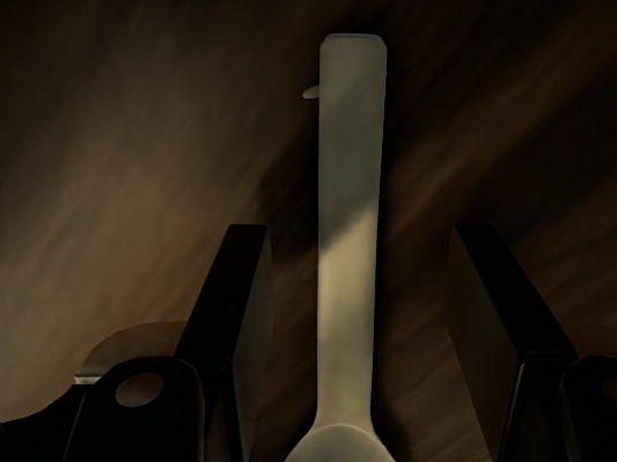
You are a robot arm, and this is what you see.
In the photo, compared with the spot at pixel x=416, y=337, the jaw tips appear higher.
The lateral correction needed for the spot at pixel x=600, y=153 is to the right.
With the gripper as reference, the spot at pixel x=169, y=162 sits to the left.
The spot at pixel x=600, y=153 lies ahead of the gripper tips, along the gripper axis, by 0.5cm.
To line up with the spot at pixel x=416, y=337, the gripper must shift right.
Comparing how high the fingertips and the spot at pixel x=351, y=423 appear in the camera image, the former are higher.
